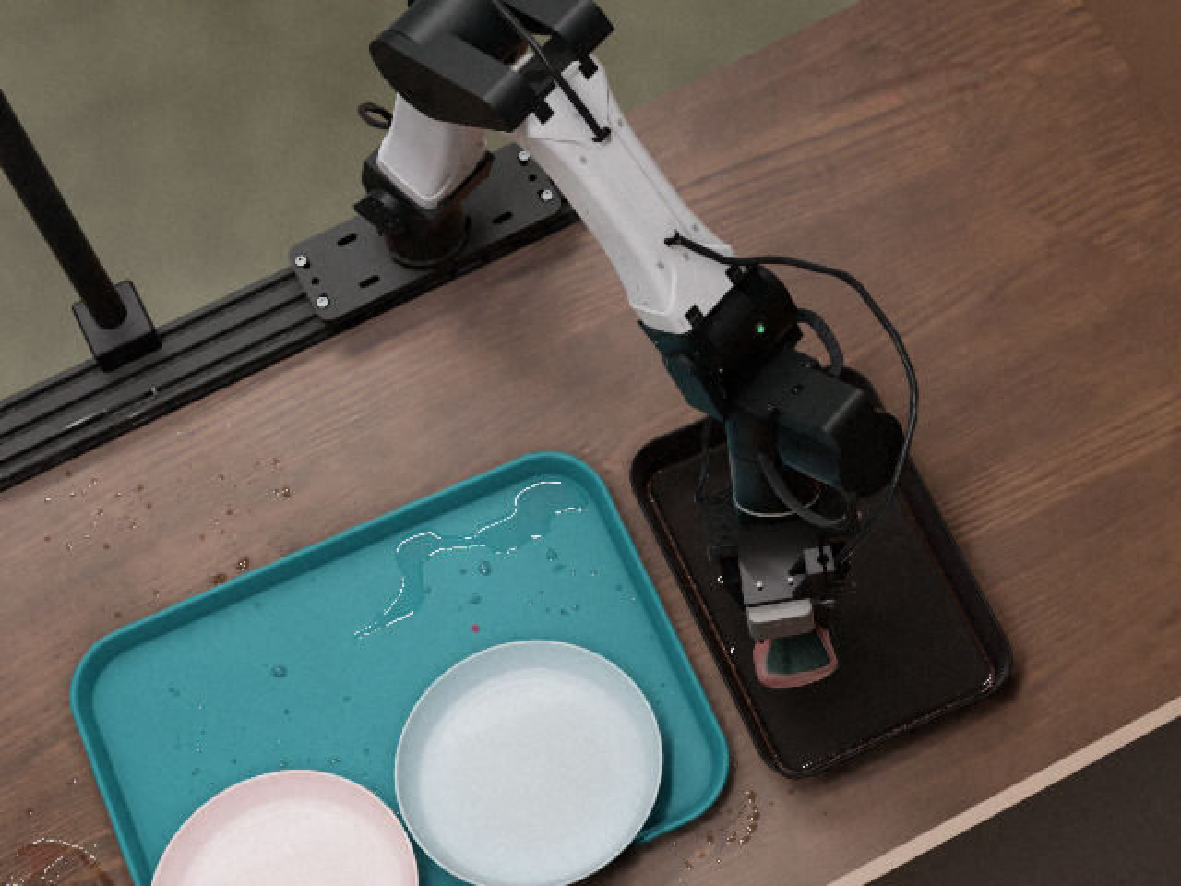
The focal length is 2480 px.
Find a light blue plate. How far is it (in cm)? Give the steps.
Location: (482, 802)
Edges: (394, 763), (662, 763)
Apparent size = 662 - 394 = 268 px
Actual size ≈ 18.4 cm
Distance from the camera = focal length * actual size / apparent size = 2480 * 18.4 / 268 = 170.3 cm
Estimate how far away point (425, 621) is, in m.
1.76
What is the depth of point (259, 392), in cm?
184.2
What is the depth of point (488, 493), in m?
1.80
